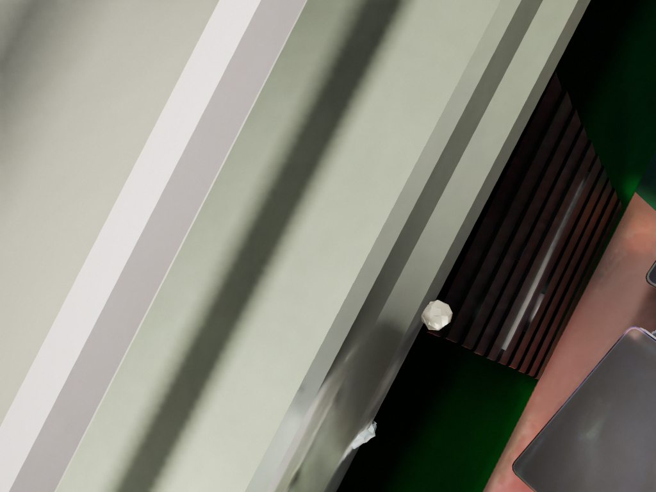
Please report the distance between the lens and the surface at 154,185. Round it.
11 inches.
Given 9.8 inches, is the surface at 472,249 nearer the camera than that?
Nope.
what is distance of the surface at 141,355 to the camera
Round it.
19 inches.
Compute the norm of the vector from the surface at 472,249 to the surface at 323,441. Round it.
7 inches.
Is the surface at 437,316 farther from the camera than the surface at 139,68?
Nope.
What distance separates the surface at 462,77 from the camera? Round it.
17 inches.
